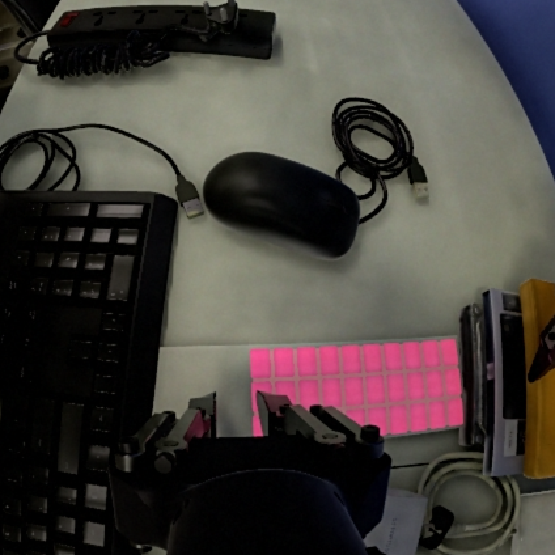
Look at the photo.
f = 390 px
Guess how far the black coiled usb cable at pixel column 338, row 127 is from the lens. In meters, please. About 0.311 meters
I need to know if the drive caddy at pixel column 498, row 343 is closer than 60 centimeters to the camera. Yes
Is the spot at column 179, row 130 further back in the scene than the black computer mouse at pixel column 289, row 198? Yes
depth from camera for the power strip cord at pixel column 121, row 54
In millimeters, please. About 296 millimeters
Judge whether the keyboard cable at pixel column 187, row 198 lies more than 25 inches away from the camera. No
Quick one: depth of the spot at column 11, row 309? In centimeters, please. About 20.8 centimeters
